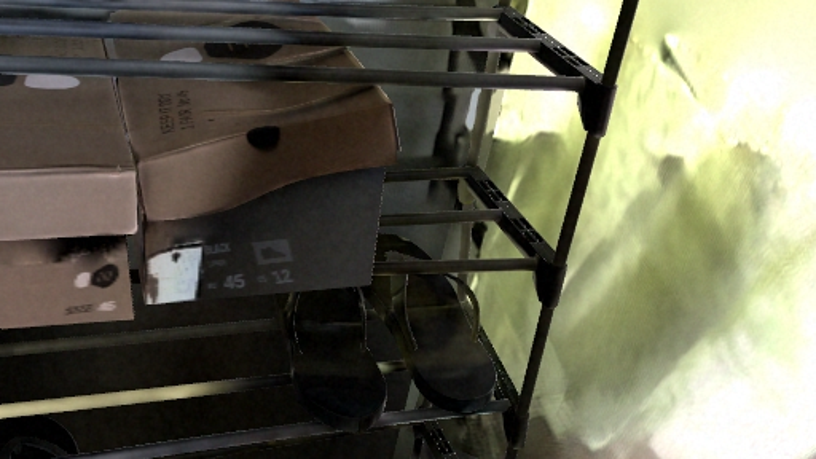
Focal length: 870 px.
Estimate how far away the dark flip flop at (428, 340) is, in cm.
92.8
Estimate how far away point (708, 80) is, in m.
1.095
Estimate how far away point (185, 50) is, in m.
0.731
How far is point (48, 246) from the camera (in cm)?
56.1
